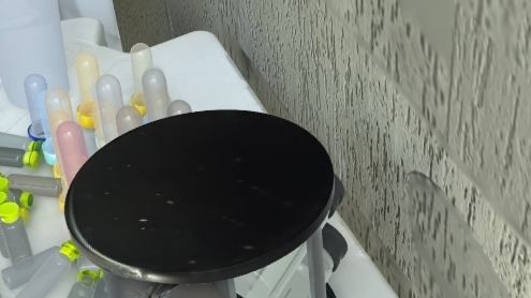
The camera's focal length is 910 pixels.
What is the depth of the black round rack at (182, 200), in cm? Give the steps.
Actual size ≈ 15.1 cm
Edges: (103, 274), (323, 263)
Apparent size = sqrt((323 - 103)^2 + (274 - 263)^2) = 220 px
Distance from the camera = focal length * actual size / apparent size = 910 * 15.1 / 220 = 62.5 cm
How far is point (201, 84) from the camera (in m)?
0.996
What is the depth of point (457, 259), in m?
0.689
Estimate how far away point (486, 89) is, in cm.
56.9
